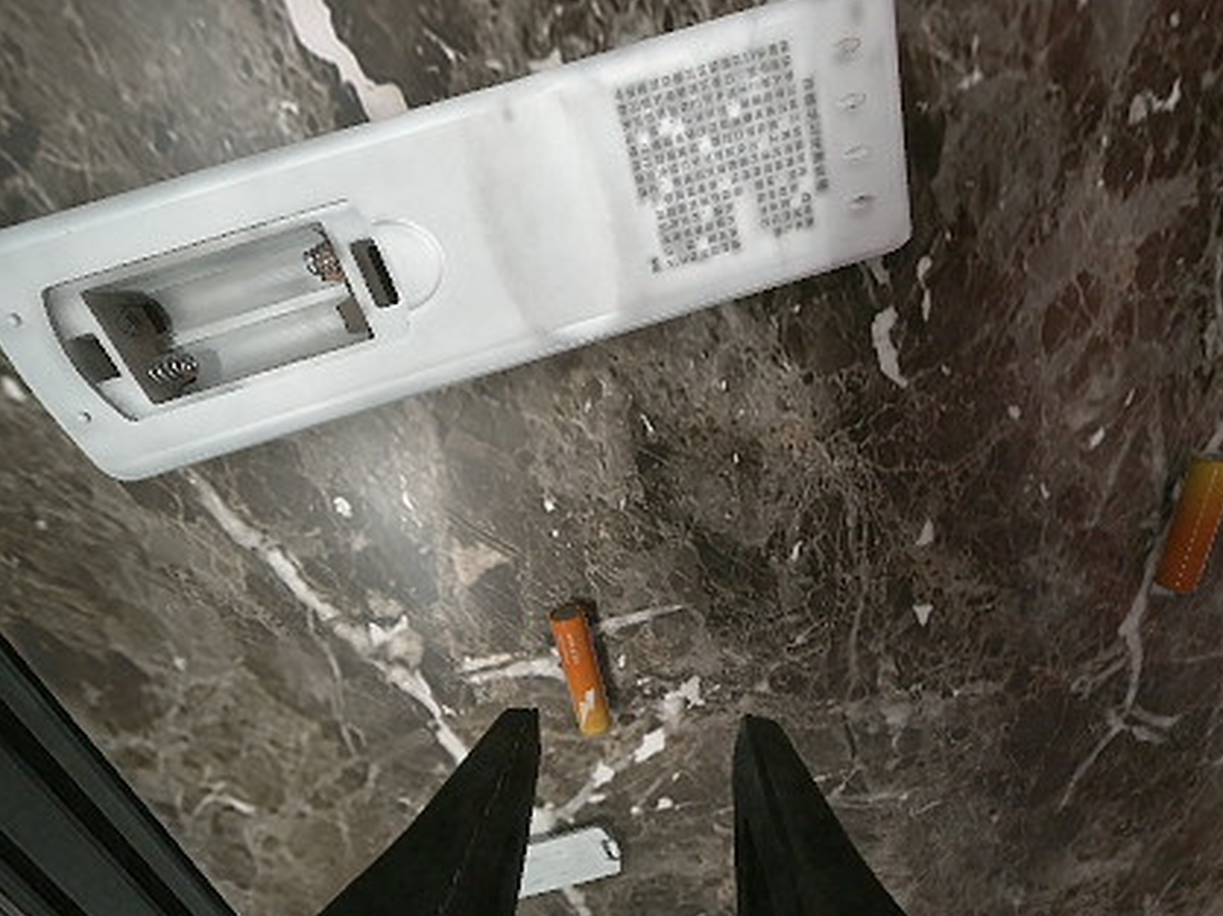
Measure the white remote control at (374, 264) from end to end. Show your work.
Actual size ≈ 17.4 cm
Edge pixels: (17, 370), (900, 108)
Size in the image = √((900 - 17)² + (370 - 108)²) = 921 px
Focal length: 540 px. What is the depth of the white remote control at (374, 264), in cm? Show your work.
Depth = focal length × actual size / size in the image = 540 × 17.4 / 921 = 10.2 cm
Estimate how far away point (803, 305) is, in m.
0.13
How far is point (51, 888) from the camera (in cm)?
18.3
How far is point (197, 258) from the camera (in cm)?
9.9
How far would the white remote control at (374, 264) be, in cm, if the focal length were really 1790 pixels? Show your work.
Depth = focal length × actual size / size in the image = 1790 × 17.4 / 921 = 33.8 cm
